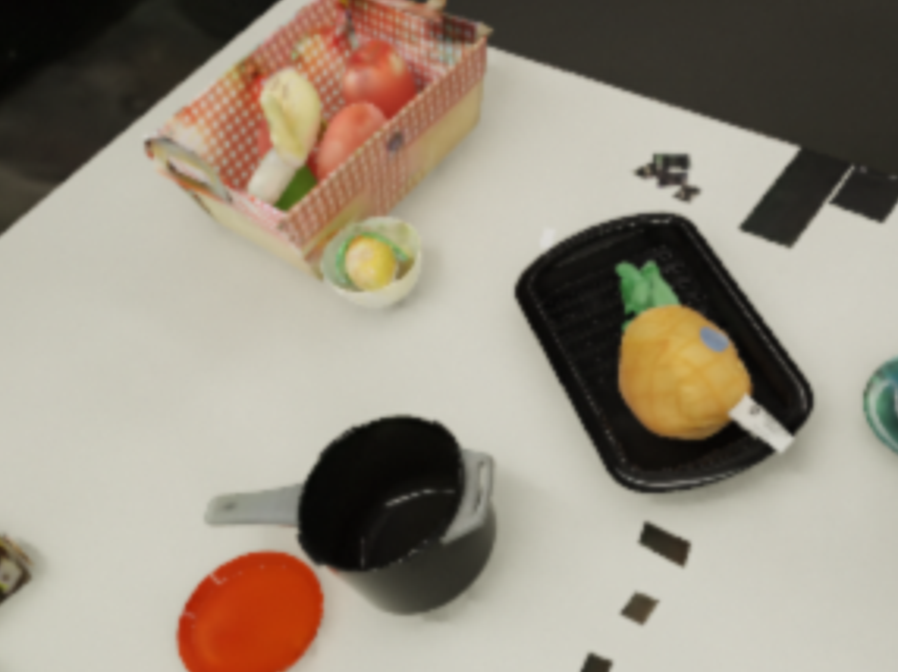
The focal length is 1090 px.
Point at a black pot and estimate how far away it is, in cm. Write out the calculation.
Pixel: (416, 513)
Endpoints: (329, 569), (407, 414)
Span in pixels = √((407 − 329)² + (569 − 414)²) = 174 px
Physical span ≈ 11.1 cm
Distance from the camera = focal length × physical span / span in pixels = 1090 × 11.1 / 174 = 69.5 cm
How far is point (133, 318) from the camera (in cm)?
93.0
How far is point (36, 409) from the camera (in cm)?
88.4
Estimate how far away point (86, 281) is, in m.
0.965
